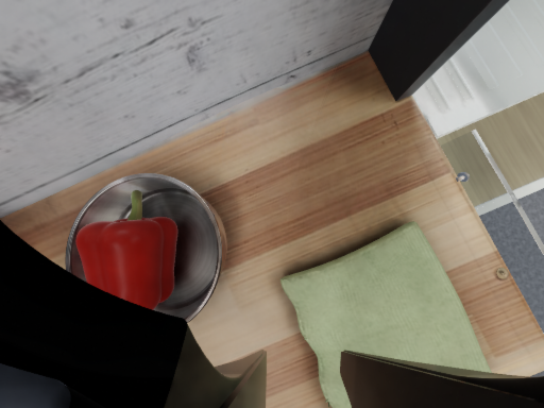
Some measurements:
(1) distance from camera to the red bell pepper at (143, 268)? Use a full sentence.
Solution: Seen from the camera, the red bell pepper at (143, 268) lies at a depth of 10.1 cm.
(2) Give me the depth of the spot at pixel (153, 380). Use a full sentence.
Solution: The spot at pixel (153, 380) sits 3.0 cm from the camera.
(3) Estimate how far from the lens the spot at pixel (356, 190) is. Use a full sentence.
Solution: Along the camera's viewing axis, the spot at pixel (356, 190) is 13.6 cm out.
